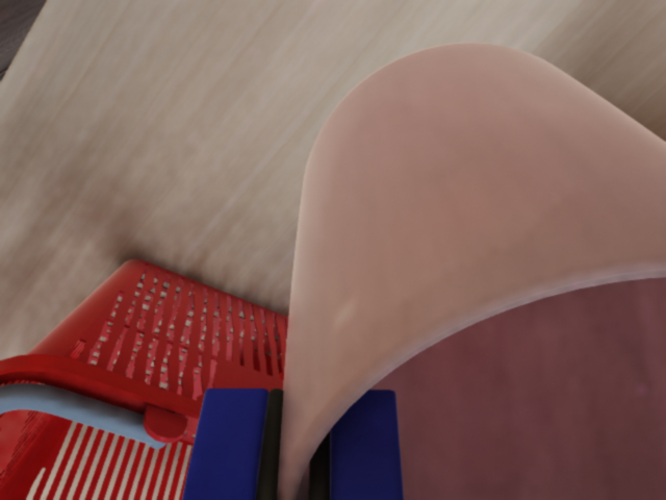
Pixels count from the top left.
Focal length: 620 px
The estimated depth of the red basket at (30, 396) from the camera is 21.7cm.
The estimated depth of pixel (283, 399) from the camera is 8.7cm.
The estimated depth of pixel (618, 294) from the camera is 14.4cm.
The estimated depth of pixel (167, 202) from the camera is 34.3cm.
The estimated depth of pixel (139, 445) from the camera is 41.8cm.
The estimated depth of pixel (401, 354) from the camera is 6.2cm.
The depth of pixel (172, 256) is 36.1cm.
